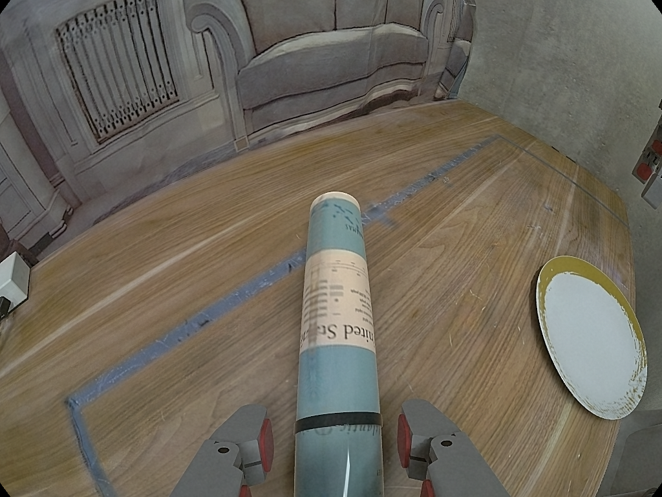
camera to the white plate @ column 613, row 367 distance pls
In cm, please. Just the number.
21.5
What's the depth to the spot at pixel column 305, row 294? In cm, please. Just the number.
24.0
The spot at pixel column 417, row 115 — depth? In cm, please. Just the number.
67.8
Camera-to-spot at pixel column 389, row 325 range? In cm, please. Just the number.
27.0
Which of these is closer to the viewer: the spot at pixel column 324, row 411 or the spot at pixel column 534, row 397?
spot at pixel column 324, row 411
